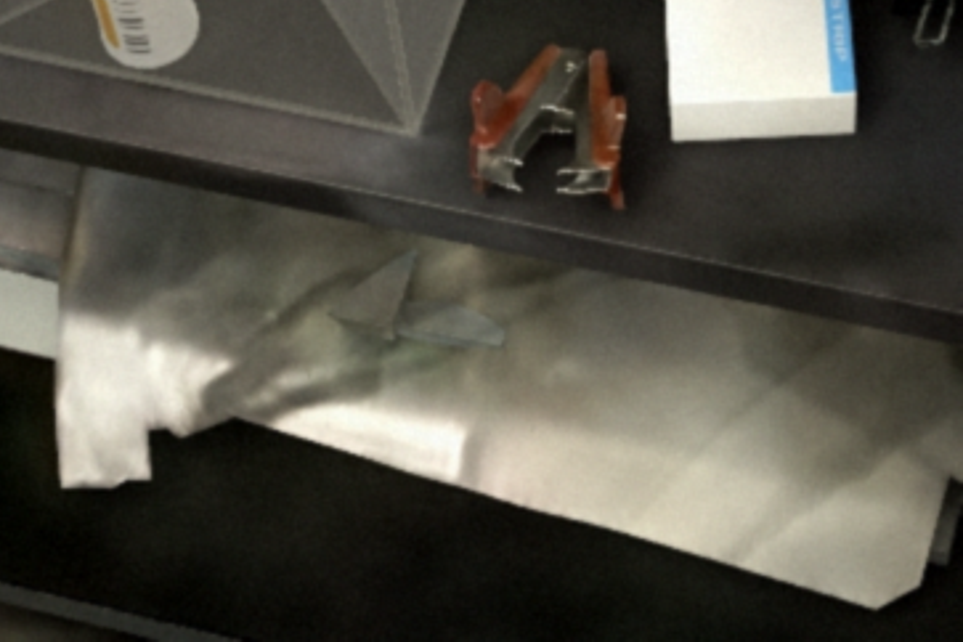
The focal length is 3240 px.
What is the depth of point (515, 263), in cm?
128.3
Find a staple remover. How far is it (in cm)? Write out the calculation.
Location: (518, 115)
Edge pixels: (475, 121), (622, 129)
Span in pixels = √((622 - 475)² + (129 - 121)²) = 147 px
Real span ≈ 4.3 cm
Depth = focal length × real span / span in pixels = 3240 × 4.3 / 147 = 94.8 cm
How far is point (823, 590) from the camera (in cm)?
123.7
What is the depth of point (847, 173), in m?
0.946
